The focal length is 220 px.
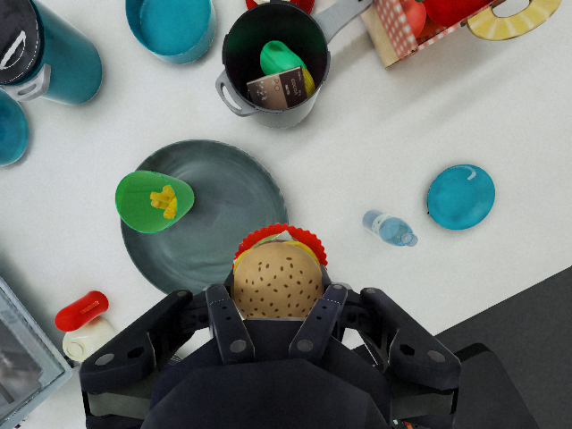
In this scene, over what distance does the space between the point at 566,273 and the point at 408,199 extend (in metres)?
1.535

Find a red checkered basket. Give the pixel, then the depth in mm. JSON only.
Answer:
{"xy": [385, 23], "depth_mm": 247}

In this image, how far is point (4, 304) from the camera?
1.134 ft

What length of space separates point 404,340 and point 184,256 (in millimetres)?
348

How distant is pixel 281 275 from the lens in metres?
0.139

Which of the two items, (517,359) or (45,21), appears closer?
(45,21)

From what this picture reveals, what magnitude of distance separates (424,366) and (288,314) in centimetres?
8.0

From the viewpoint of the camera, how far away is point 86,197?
1.182 feet

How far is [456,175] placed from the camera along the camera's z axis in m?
0.329

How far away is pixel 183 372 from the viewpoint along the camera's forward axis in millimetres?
79

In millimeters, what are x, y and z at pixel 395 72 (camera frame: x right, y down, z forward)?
(157, -203, 315)

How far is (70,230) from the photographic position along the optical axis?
1.216ft

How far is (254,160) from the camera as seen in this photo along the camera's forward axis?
30.4 cm

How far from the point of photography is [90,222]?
0.367 m

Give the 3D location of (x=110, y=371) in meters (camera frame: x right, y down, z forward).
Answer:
(-0.062, 0.056, 0.078)

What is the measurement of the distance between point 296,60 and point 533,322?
5.883ft

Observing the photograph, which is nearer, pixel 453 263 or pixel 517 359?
pixel 453 263

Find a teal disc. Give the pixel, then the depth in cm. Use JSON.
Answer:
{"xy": [467, 188], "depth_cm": 33.3}

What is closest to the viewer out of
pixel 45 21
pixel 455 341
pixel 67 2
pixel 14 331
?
pixel 45 21

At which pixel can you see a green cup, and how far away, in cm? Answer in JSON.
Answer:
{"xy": [132, 197], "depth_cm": 29.3}
